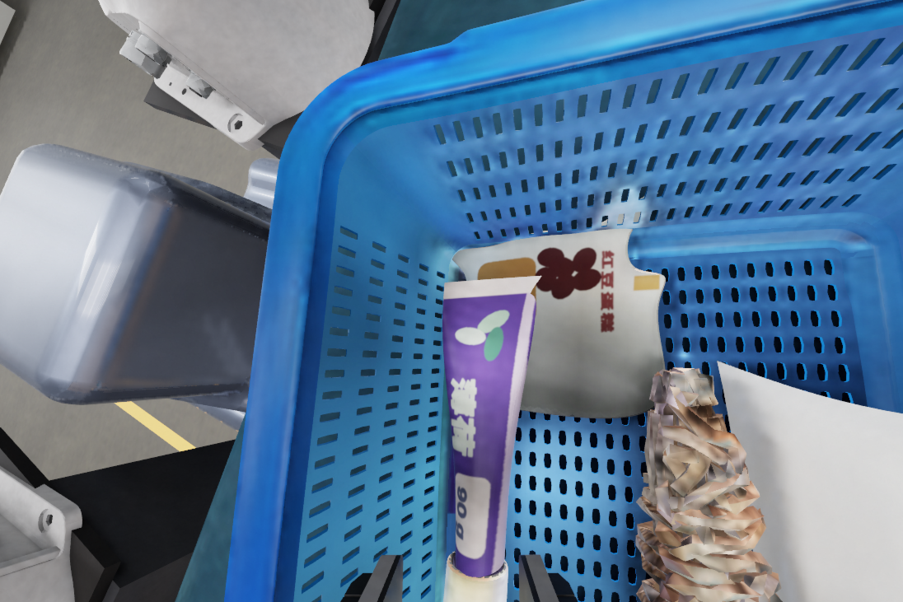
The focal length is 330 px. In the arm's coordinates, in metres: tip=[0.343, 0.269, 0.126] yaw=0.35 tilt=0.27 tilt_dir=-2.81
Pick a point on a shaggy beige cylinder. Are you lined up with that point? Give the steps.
Shaggy beige cylinder: at (696, 480)
Where the gripper would land: (491, 528)
Gap right in the image ≈ 0.079 m
Gap up in the image ≈ 0.032 m
Image right, in the arm's axes = (cos(yaw), sin(yaw)) = (cos(0.35), sin(0.35)) = (0.939, 0.343)
Image up, in the arm's axes = (-sin(yaw), cos(yaw)) = (-0.343, 0.939)
Move = gap right × image right + gap up × image up = 0.079 × (0.939, 0.343) + 0.032 × (-0.343, 0.939) = (0.063, 0.057) m
Goal = tip + move = (0.343, 0.269) + (0.063, 0.057) = (0.406, 0.326) m
Distance to move = √(0.063² + 0.057²) = 0.085 m
Lined up (within 0.02 m)? 0.085 ≥ 0.02, so no
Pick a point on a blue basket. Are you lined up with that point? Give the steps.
Blue basket: at (404, 181)
Where the gripper would land: (491, 528)
Gap right in the image ≈ -0.029 m
Gap up in the image ≈ 0.151 m
Image right, in the arm's axes = (cos(yaw), sin(yaw)) = (cos(0.35), sin(0.35)) = (0.939, 0.343)
Image up, in the arm's axes = (-sin(yaw), cos(yaw)) = (-0.343, 0.939)
Move = gap right × image right + gap up × image up = -0.029 × (0.939, 0.343) + 0.151 × (-0.343, 0.939) = (-0.079, 0.132) m
Goal = tip + move = (0.343, 0.269) + (-0.079, 0.132) = (0.264, 0.401) m
Distance to move = √((-0.079)² + 0.132²) = 0.154 m
Lined up (within 0.02 m)? 0.154 ≥ 0.02, so no
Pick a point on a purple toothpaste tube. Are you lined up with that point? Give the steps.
Purple toothpaste tube: at (477, 332)
Where the gripper would land: (491, 528)
Gap right in the image ≈ -0.008 m
Gap up in the image ≈ 0.090 m
Image right, in the arm's axes = (cos(yaw), sin(yaw)) = (cos(0.35), sin(0.35)) = (0.939, 0.343)
Image up, in the arm's axes = (-sin(yaw), cos(yaw)) = (-0.343, 0.939)
Move = gap right × image right + gap up × image up = -0.008 × (0.939, 0.343) + 0.090 × (-0.343, 0.939) = (-0.038, 0.082) m
Goal = tip + move = (0.343, 0.269) + (-0.038, 0.082) = (0.305, 0.351) m
Distance to move = √((-0.038)² + 0.082²) = 0.090 m
Lined up (within 0.02 m)? 0.090 ≥ 0.02, so no
